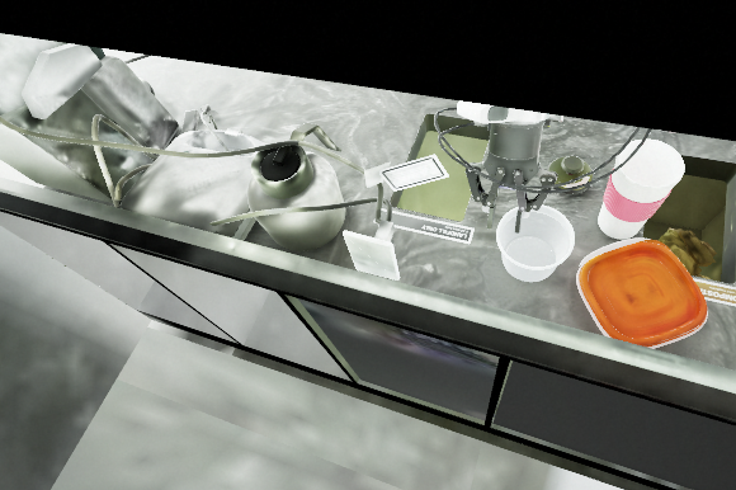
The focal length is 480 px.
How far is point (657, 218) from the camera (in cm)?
115.8
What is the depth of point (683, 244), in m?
0.959
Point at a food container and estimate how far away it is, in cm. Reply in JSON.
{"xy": [637, 239], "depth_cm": 74.6}
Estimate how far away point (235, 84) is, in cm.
111.5
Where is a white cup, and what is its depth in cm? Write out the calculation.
Position in the image: (624, 207)
Edges: (601, 229), (672, 148)
Apparent size = √((672 − 601)² + (229 − 148)²) = 108 px
Actual size ≈ 16.9 cm
Distance from the camera = focal length × actual size / apparent size = 480 × 16.9 / 108 = 75.1 cm
